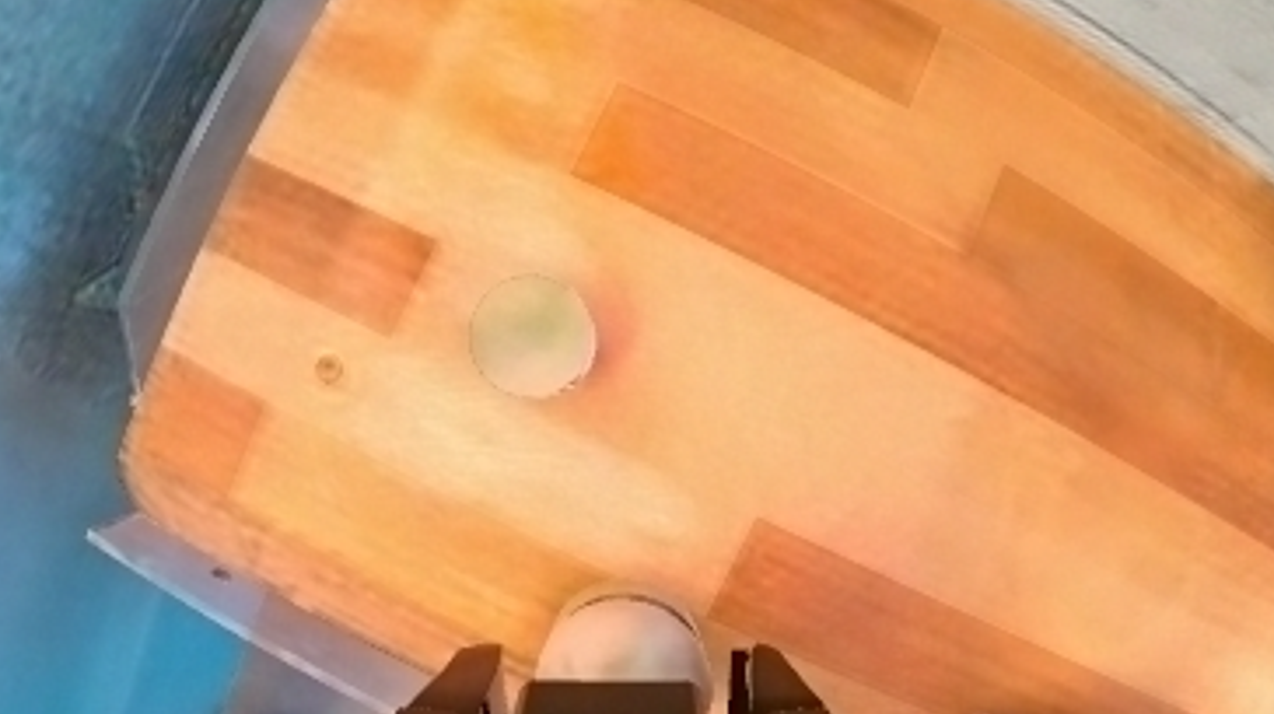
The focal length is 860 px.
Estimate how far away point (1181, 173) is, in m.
0.224
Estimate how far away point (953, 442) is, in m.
0.224
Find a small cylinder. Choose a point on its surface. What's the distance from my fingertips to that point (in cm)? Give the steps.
Where the fingertips would meet: at (615, 680), depth ~ 19.6 cm
Small cylinder: at (533, 309), depth ~ 19.3 cm
Ahead = object depth - fingertip depth = 19.3 - 19.6 = -0.3 cm
Right of the fingertips ~ -1.8 cm
Down from the fingertips ~ -8.7 cm
Distance = sqrt(ahead**2 + right**2 + down**2) = sqrt((-0.3)**2 + (-1.8)**2 + (-8.7)**2) = 8.9 cm
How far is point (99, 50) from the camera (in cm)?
22.0
